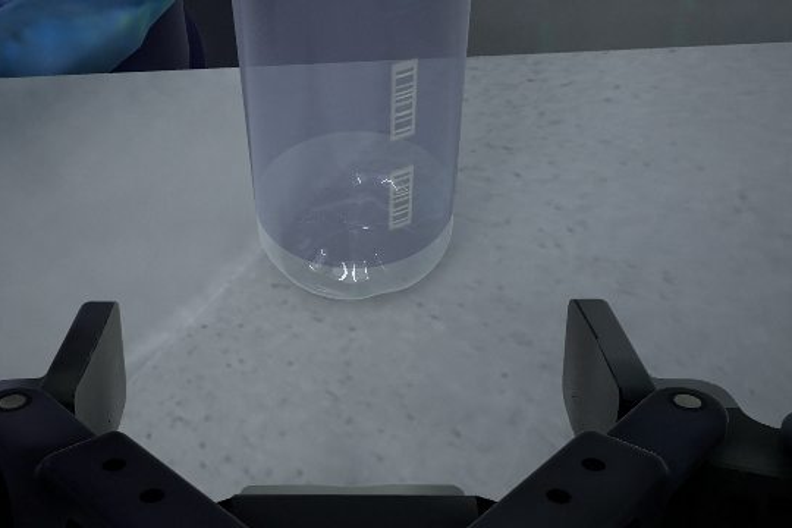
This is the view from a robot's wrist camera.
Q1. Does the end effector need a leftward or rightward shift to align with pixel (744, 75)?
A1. right

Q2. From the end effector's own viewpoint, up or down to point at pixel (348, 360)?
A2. down

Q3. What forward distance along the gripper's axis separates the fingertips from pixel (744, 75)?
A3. 26.1 cm

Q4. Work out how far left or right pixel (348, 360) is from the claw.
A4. 0.4 cm right

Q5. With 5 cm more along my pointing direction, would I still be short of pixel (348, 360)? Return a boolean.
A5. true

